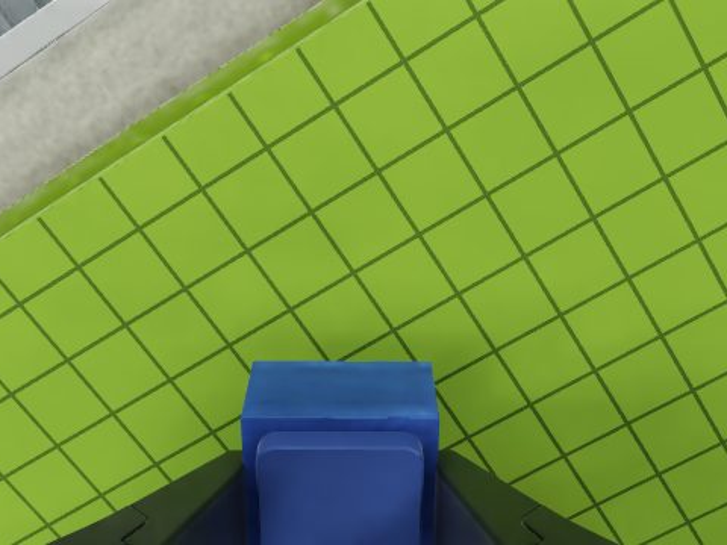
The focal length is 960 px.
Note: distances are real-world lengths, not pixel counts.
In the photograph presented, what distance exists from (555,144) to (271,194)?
5.8cm

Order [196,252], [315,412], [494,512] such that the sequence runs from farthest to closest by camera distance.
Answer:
[196,252], [315,412], [494,512]

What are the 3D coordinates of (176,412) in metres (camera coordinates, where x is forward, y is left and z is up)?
(0.216, 0.042, -0.032)

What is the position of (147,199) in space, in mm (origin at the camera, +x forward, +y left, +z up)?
(197, 44, 15)

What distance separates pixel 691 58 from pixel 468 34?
1.70 inches

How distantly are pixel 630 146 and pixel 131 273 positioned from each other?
10.6 centimetres

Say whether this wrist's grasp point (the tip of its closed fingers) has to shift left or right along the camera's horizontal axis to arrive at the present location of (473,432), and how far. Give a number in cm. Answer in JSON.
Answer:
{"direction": "right", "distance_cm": 2.7}

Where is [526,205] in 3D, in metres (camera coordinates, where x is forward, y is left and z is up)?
(0.197, -0.033, 0.014)

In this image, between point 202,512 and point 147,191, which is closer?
point 202,512

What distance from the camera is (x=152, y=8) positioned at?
0.624ft

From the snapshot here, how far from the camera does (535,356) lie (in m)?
0.210

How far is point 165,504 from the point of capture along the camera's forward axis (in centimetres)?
13.3

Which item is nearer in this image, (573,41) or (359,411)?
(359,411)

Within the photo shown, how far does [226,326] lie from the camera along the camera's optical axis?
0.208 metres

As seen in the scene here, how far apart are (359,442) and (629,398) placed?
0.087 m

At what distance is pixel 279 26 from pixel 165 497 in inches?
3.87

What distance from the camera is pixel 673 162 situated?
0.193 m

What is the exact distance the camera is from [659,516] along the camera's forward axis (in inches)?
8.93

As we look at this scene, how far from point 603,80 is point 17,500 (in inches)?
6.36

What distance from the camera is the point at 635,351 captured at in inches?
8.26

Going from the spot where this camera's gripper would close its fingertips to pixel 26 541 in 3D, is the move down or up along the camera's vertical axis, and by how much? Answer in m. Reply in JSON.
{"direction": "down", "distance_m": 0.030}

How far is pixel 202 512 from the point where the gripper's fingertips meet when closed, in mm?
43

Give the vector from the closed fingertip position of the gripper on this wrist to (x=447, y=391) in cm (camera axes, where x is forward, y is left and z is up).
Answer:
(4.5, -2.1, 0.8)

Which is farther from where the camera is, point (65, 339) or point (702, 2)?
point (65, 339)

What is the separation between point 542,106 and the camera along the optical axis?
18.9cm

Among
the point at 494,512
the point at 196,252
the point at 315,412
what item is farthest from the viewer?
the point at 196,252

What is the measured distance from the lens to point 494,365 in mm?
211
